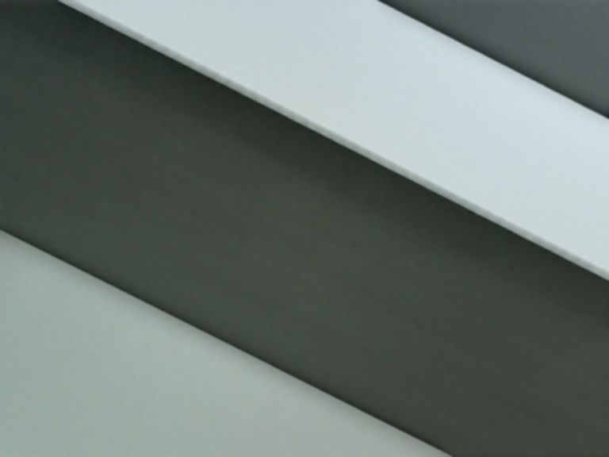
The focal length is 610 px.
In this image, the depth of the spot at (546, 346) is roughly 0.122 meters.
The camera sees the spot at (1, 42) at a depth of 0.114 meters.
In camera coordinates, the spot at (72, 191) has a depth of 0.144 meters.
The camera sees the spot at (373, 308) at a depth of 0.135 meters.
